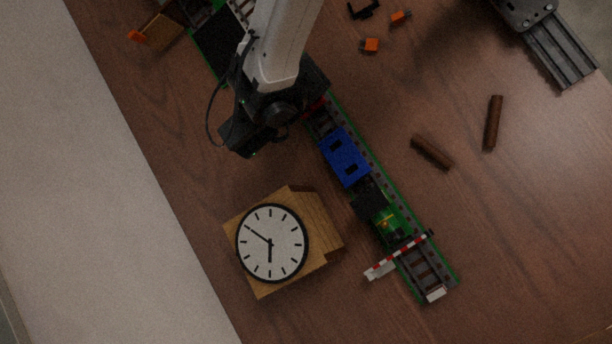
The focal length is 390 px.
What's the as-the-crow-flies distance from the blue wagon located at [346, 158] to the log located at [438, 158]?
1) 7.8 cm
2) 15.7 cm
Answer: 2
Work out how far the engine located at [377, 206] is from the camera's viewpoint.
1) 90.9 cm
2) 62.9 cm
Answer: 2
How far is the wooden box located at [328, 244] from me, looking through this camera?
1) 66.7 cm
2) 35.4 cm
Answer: 1
